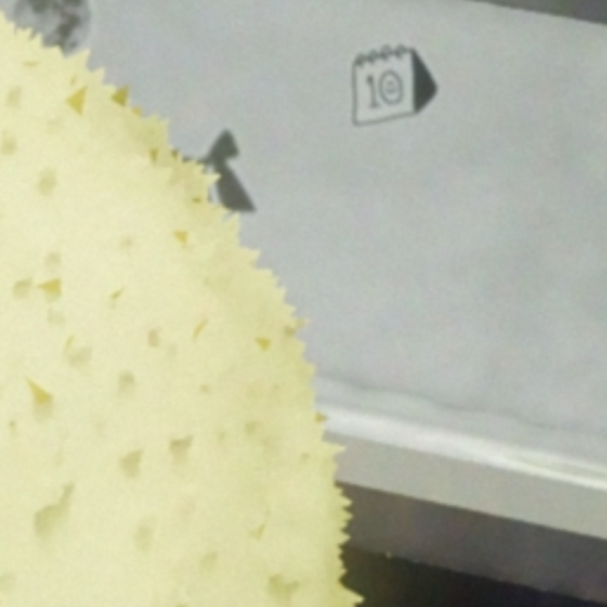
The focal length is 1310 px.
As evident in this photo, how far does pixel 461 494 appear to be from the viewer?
39.9 cm

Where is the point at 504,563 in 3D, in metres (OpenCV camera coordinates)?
(0.101, 0.133, 0.689)

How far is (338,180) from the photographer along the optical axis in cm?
68.4

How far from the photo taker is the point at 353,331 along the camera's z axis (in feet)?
2.248

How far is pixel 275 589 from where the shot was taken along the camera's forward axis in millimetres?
104

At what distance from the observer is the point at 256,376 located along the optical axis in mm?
114

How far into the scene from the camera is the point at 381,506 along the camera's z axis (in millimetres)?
686

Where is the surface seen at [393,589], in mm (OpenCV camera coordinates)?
(45, 147, 685)

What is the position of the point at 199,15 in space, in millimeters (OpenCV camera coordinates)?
(-54, -150, 681)

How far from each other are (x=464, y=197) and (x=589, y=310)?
0.279 ft

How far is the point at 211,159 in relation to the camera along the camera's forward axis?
682 millimetres

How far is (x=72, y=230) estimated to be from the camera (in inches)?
4.24

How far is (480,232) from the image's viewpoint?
2.253ft
